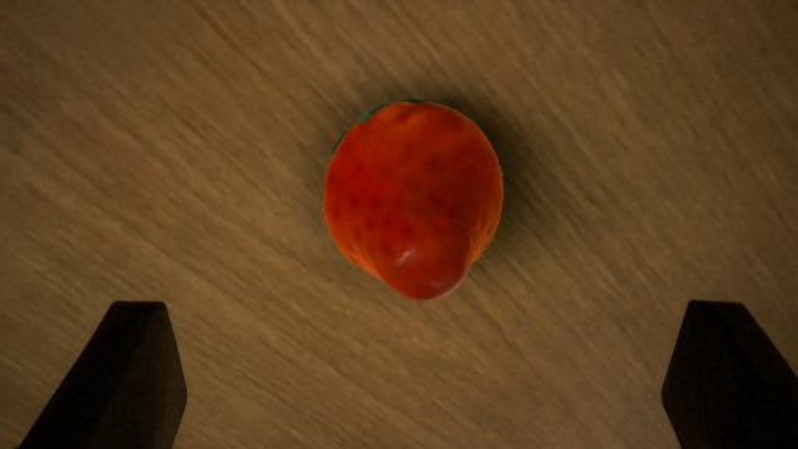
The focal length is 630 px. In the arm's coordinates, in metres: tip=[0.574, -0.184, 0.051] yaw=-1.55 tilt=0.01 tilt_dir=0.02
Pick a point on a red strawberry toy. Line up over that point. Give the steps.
Red strawberry toy: at (430, 167)
Spot straight below the gripper: (419, 258)
Error right in the picture ≈ 0.003 m
Error up in the picture ≈ 0.010 m
Picture right, in the arm's axes = (cos(yaw), sin(yaw)) = (cos(-1.55), sin(-1.55)) = (0.021, -1.000)
Picture up, in the arm's axes = (-sin(yaw), cos(yaw)) = (1.000, 0.021)
Move = error right · picture right + error up · picture up = 0.003 · (0.021, -1.000) + 0.010 · (1.000, 0.021) = (0.010, -0.003) m
Goal = tip + move = (0.574, -0.184) + (0.010, -0.003) = (0.584, -0.187) m
Distance to move = √(0.010² + (-0.003)²) = 0.010 m
Lined up already (within 0.02 m)? 0.010 < 0.02, so yes
